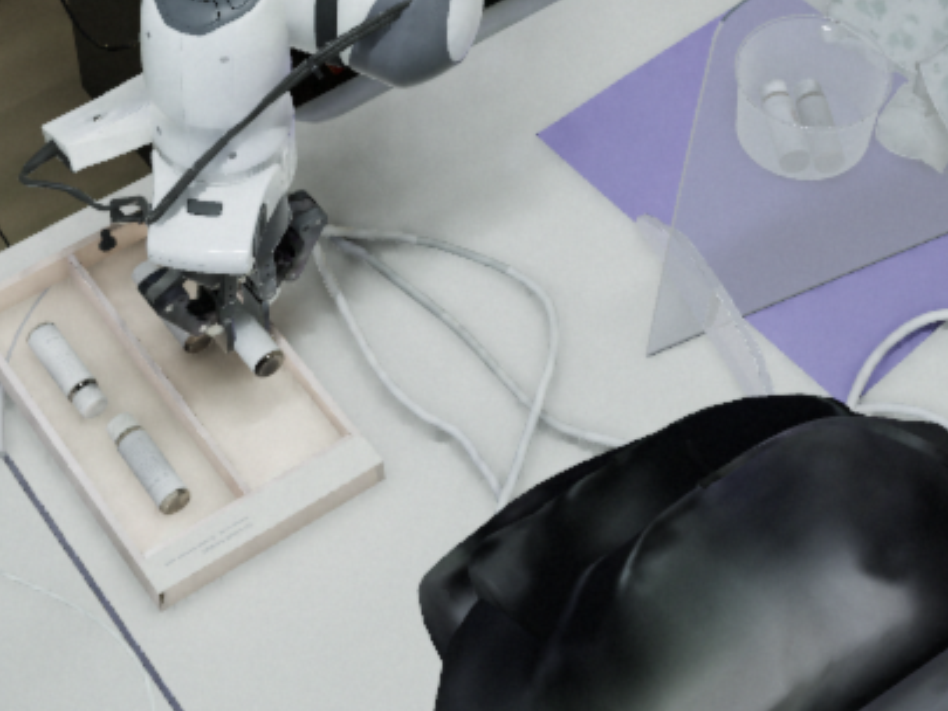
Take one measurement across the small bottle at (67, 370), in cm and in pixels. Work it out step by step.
Actual span ≈ 8.0 cm
Opposite edges: (35, 326), (99, 413)
Span in the image = √((99 - 35)² + (413 - 326)²) = 108 px
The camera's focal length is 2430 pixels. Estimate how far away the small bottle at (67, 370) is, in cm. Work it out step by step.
Distance = focal length · actual span / span in the image = 2430 · 8.0 / 108 = 180.0 cm
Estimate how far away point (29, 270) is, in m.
1.756
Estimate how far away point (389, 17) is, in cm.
141.8
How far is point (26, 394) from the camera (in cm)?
168.5
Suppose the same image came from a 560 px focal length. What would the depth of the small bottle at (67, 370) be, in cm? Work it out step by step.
Distance = focal length · actual span / span in the image = 560 · 8.0 / 108 = 41.5 cm
